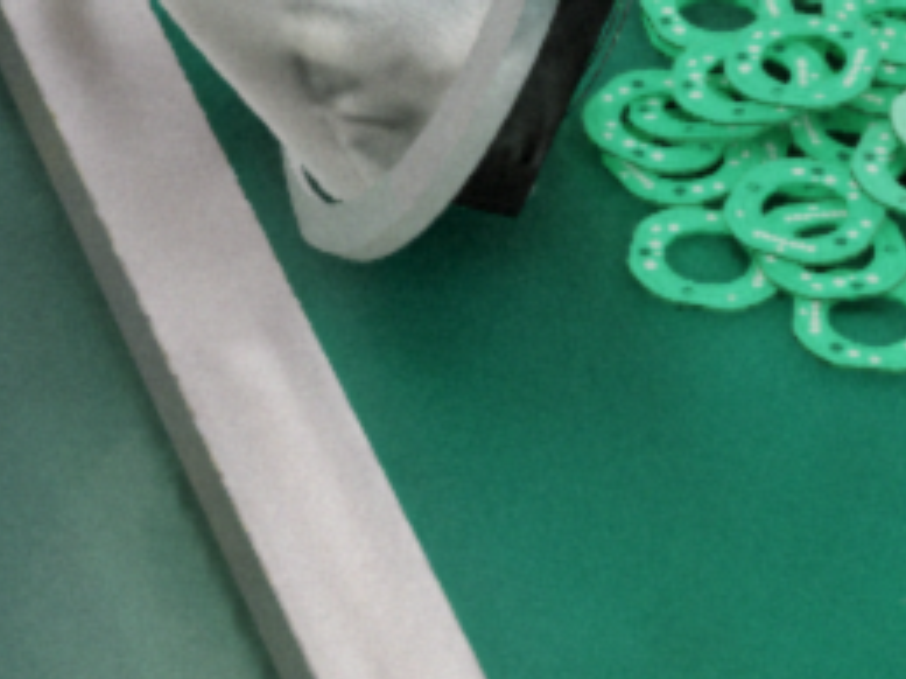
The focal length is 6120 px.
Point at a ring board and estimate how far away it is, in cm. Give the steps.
Location: (750, 43)
Opposite edges: (724, 63), (880, 63)
Apparent size = 880 - 724 = 156 px
Actual size: about 4.2 cm
Distance = focal length * actual size / apparent size = 6120 * 4.2 / 156 = 164.8 cm
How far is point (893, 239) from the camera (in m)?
1.610
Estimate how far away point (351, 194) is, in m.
1.579
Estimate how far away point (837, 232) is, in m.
1.606
